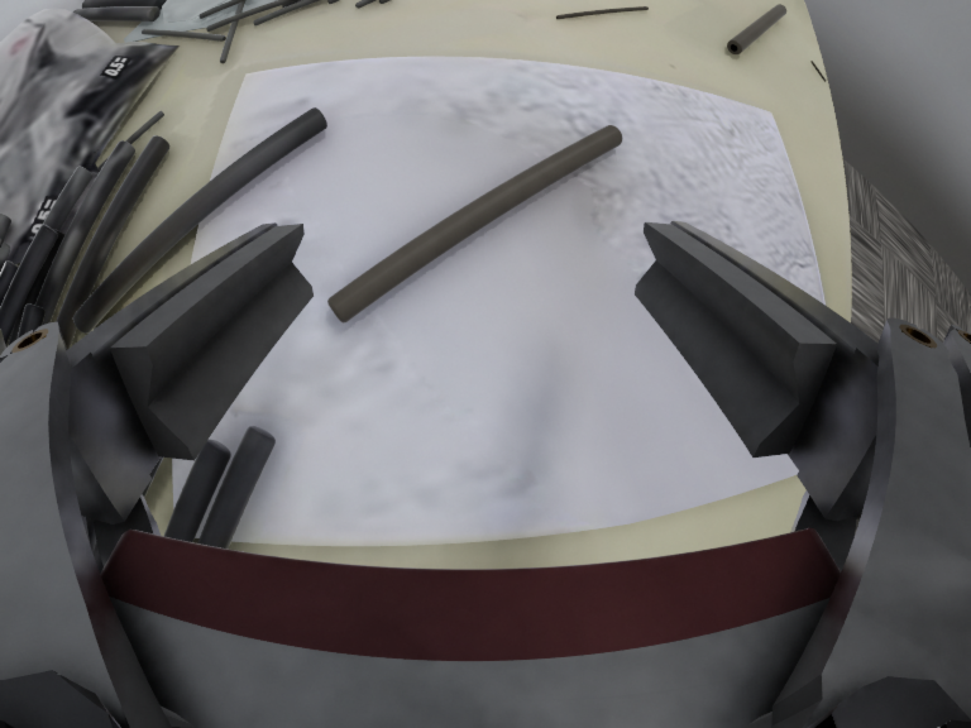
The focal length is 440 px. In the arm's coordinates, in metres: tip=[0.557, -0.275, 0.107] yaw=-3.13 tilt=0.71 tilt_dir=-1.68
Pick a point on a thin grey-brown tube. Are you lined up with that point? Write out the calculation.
Thin grey-brown tube: at (393, 273)
Where the gripper would land if lowered straight down: (463, 284)
Error right in the image: about -0.024 m
Error up in the image: about 0.000 m
Image right, in the arm's axes = (cos(yaw), sin(yaw)) = (cos(-3.13), sin(-3.13)) = (-1.000, -0.012)
Image up, in the arm's axes = (-sin(yaw), cos(yaw)) = (0.012, -1.000)
Move = error right * image right + error up * image up = -0.024 * (-1.000, -0.012) + 0.000 * (0.012, -1.000) = (0.024, 0.000) m
New position = tip + move = (0.557, -0.275) + (0.024, 0.000) = (0.581, -0.275) m
Distance to move = sqrt(0.024^2 + 0.000^2) = 0.024 m
Lined up (within 0.02 m)? 0.024 >= 0.02, so no
